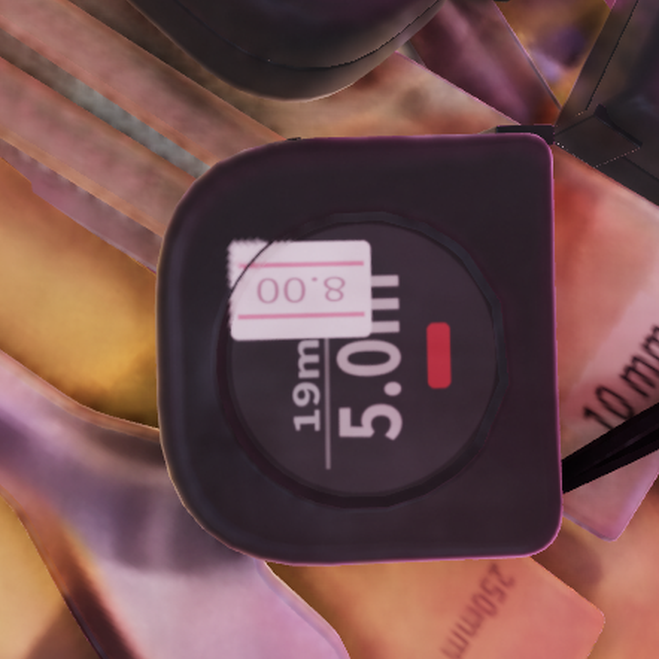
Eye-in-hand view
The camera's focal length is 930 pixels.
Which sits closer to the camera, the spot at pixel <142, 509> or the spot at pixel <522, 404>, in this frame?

the spot at pixel <522, 404>

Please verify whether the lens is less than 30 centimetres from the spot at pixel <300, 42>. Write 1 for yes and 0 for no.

1

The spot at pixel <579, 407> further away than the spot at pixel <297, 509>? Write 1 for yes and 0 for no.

1

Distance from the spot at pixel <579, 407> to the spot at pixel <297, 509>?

7.2 centimetres

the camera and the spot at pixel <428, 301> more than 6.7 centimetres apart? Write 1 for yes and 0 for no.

1

